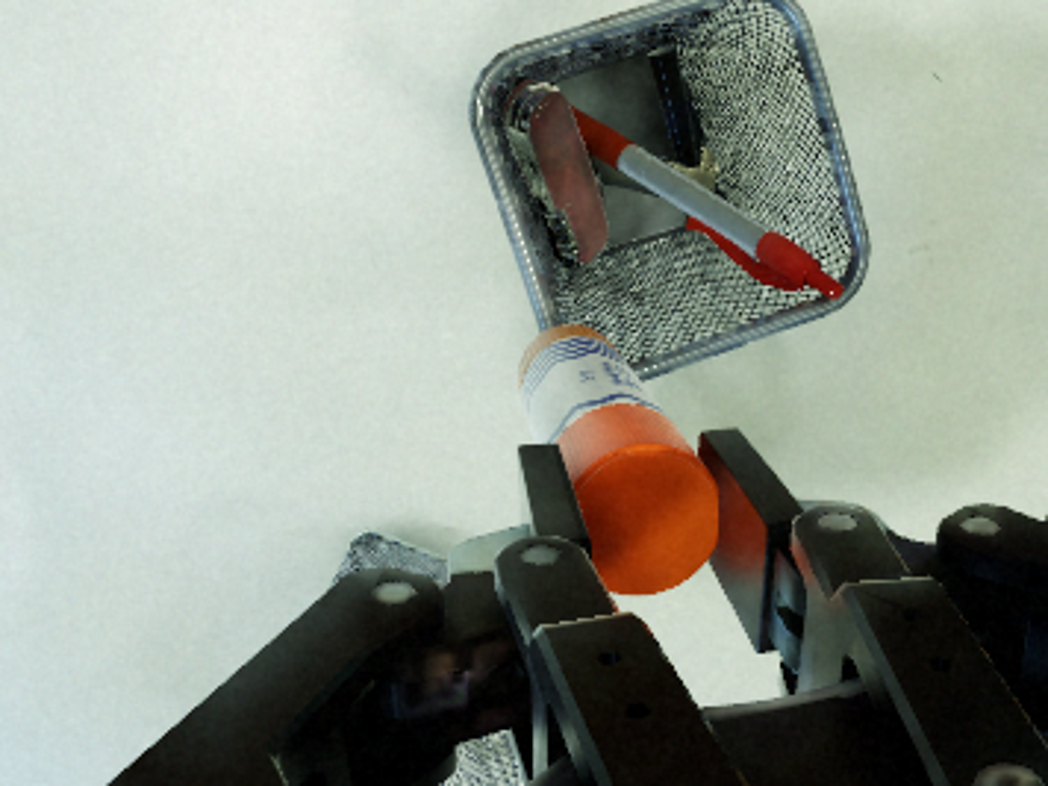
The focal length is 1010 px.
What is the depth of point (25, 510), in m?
0.40
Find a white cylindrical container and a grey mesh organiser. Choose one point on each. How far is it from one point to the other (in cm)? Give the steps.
White cylindrical container: at (554, 363), depth ≈ 22.1 cm
Grey mesh organiser: at (619, 78), depth ≈ 36.8 cm
Gap in the image plane ≈ 10.5 cm
Depth gap = 36.8 - 22.1 = 14.7 cm
Total distance = √(gap in the image plane² + depth gap²) = √(10.5² + 14.7²) = 18.1 cm
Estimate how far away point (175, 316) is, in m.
0.39
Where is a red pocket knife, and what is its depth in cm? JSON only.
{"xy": [560, 175], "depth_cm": 32.0}
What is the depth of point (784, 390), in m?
0.40
